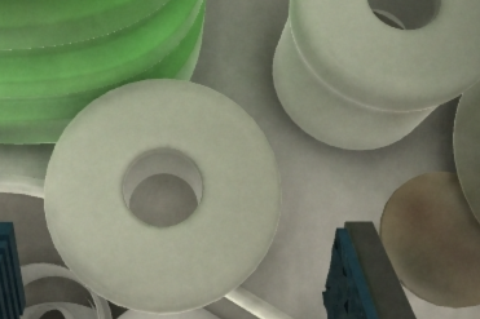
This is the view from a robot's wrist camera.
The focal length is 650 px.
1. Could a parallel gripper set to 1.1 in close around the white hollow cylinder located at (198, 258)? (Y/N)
N
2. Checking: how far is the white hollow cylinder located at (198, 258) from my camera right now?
about 5.8 in
